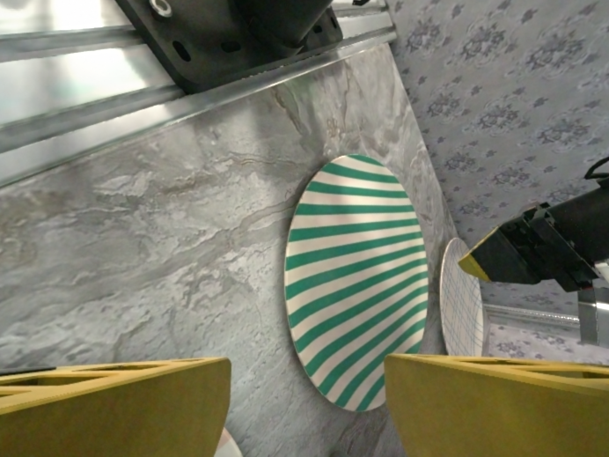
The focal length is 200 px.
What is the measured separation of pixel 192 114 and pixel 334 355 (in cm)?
20.5

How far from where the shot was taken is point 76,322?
83mm

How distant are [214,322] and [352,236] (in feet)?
0.458

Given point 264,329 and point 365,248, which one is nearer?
point 264,329

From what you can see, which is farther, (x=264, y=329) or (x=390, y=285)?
(x=390, y=285)

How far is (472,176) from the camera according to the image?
0.424 metres

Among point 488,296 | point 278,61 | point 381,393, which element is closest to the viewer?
point 278,61

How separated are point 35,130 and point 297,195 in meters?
0.141

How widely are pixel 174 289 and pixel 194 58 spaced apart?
131mm

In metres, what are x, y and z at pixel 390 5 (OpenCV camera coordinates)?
(0.140, -0.363, 0.339)

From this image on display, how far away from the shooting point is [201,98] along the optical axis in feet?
0.424

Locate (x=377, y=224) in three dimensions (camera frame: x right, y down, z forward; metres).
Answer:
(0.083, -0.004, 0.235)

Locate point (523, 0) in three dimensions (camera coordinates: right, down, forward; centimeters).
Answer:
(28.4, -29.5, 27.3)

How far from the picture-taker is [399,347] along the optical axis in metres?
0.239

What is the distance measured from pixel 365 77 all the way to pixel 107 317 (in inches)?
13.32

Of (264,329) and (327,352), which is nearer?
(264,329)

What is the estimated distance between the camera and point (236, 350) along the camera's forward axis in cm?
12.3

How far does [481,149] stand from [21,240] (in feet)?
1.838

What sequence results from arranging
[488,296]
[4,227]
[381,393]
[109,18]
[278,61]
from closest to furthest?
1. [4,227]
2. [109,18]
3. [278,61]
4. [381,393]
5. [488,296]

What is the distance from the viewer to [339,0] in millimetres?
250

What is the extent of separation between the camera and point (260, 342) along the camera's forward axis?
0.440 ft

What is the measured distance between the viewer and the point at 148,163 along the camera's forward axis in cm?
10.5

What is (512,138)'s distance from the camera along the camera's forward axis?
1.175ft
